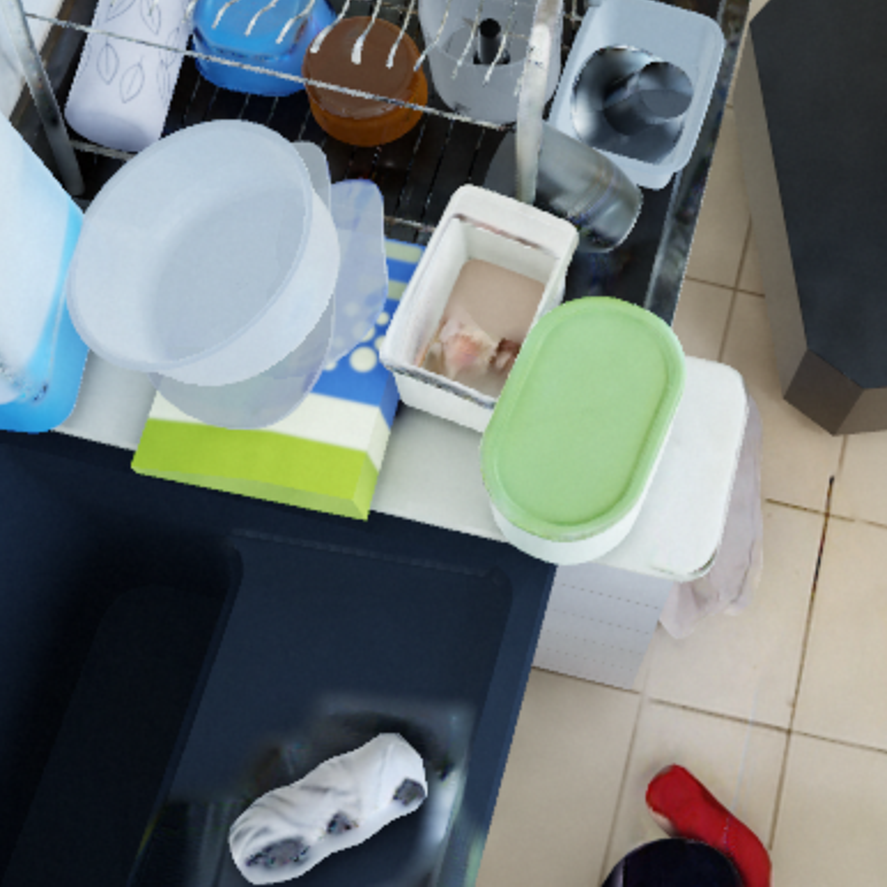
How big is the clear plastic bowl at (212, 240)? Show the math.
Actual span ~ 18.3 cm
Edges: (176, 378), (241, 120)
Apparent span = sqrt((241 - 176)**2 + (378 - 120)**2) = 266 px
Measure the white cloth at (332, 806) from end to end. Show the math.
Actual span ~ 14.0 cm
Edges: (234, 859), (422, 759)
Apparent span = sqrt((422 - 234)**2 + (859 - 759)**2) = 213 px
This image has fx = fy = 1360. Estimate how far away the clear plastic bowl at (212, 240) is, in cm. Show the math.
Distance from the camera = focal length * actual span / apparent span = 1360 * 18.3 / 266 = 93.6 cm
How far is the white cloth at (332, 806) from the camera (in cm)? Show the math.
Distance from the camera = focal length * actual span / apparent span = 1360 * 14.0 / 213 = 89.4 cm
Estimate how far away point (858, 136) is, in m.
1.828
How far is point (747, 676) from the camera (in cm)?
180.6
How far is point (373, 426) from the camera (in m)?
0.916
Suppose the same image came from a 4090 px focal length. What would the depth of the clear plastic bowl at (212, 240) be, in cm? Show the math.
Distance from the camera = focal length * actual span / apparent span = 4090 * 18.3 / 266 = 281.4 cm
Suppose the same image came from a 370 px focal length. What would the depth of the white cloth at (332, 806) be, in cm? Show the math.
Distance from the camera = focal length * actual span / apparent span = 370 * 14.0 / 213 = 24.3 cm
